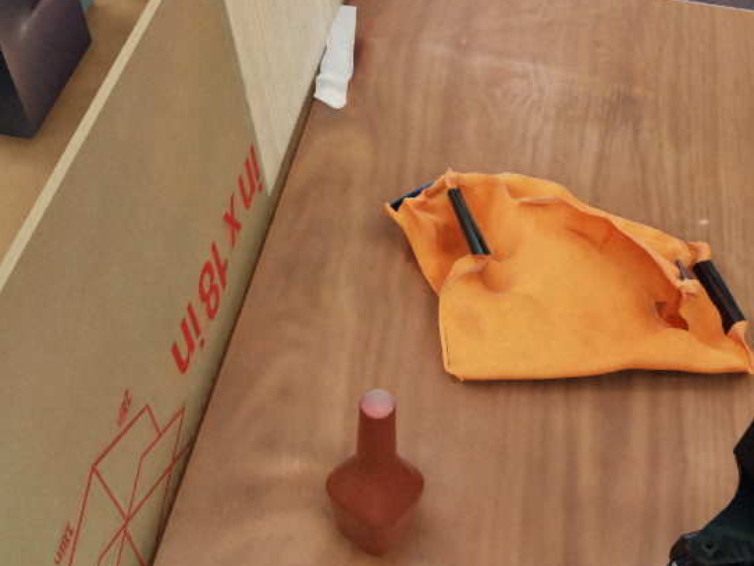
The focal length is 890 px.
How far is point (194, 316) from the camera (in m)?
0.44
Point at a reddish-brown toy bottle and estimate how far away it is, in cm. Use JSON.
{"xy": [391, 481], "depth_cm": 37.4}
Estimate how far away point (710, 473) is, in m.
0.45
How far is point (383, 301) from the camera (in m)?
0.50
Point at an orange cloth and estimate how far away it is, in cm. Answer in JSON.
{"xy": [519, 255], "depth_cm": 50.6}
